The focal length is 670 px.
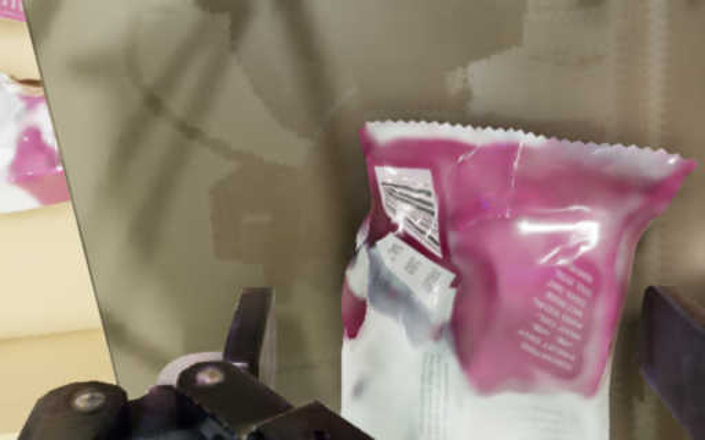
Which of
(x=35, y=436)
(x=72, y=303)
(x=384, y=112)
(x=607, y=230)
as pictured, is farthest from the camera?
(x=72, y=303)

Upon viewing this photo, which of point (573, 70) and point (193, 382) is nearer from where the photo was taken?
point (193, 382)

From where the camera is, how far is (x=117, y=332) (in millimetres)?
179

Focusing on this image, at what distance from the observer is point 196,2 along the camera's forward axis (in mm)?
155

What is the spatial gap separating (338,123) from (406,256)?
36mm

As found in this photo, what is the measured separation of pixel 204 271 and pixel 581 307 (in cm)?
9.3

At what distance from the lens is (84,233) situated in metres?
0.17

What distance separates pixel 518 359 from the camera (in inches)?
6.12

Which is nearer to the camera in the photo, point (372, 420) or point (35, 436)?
point (35, 436)

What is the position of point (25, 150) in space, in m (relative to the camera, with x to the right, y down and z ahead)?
(-0.152, -0.032, 0.312)

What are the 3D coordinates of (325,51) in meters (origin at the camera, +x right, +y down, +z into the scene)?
(-0.006, -0.040, 0.159)

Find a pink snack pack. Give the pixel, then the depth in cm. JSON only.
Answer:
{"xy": [472, 338], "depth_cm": 15.9}

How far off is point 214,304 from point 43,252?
215 mm

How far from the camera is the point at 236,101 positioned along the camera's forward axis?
0.530ft

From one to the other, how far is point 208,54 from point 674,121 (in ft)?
0.37

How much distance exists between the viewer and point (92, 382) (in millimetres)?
110

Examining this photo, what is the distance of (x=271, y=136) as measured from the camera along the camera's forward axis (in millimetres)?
164

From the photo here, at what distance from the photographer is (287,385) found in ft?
0.60
